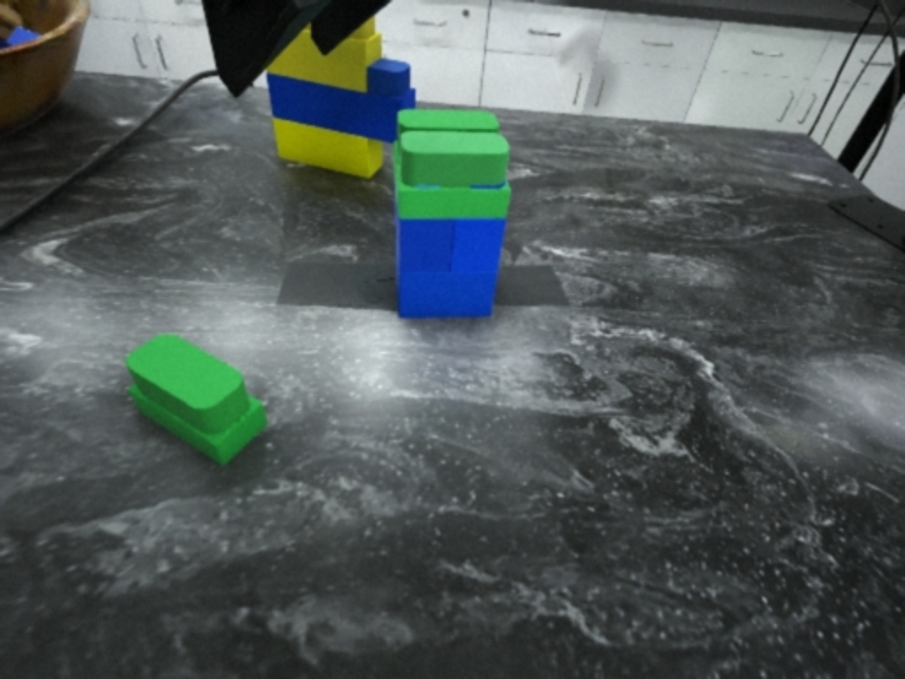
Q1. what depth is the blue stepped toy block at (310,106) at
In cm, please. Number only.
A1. 46.0

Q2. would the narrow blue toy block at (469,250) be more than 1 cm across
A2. Yep

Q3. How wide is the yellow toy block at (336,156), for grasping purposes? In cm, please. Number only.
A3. 3.6

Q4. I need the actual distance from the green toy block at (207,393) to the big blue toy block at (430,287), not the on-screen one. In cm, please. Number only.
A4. 14.8

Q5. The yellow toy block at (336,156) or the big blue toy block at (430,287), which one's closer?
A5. big blue toy block

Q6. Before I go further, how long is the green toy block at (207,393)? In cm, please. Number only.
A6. 7.2

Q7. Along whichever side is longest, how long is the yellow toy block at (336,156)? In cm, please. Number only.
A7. 10.1

